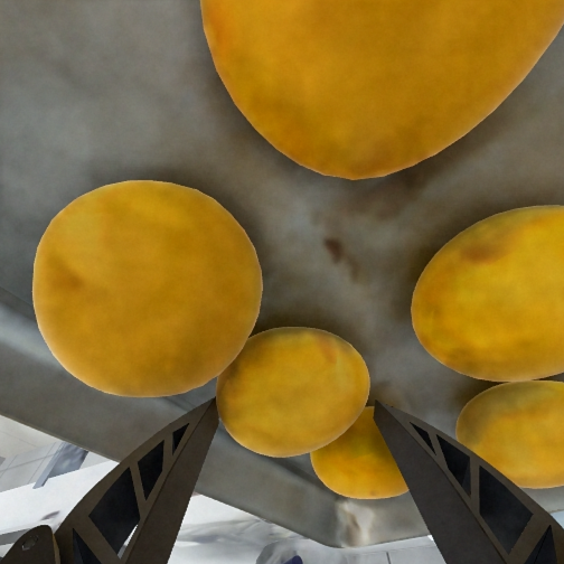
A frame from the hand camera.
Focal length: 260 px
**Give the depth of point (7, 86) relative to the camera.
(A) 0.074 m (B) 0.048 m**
A

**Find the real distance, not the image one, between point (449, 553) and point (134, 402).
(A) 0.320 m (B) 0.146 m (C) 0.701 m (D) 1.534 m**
B

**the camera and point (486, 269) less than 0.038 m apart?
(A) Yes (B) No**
B

